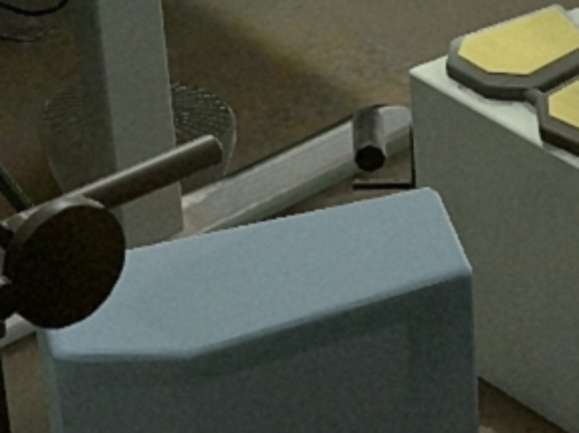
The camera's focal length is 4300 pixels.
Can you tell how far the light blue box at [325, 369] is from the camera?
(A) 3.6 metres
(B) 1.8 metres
A
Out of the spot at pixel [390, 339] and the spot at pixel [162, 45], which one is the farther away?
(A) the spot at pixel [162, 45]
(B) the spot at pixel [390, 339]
A
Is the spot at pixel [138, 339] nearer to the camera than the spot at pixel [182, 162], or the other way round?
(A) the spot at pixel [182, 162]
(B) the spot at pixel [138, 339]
A
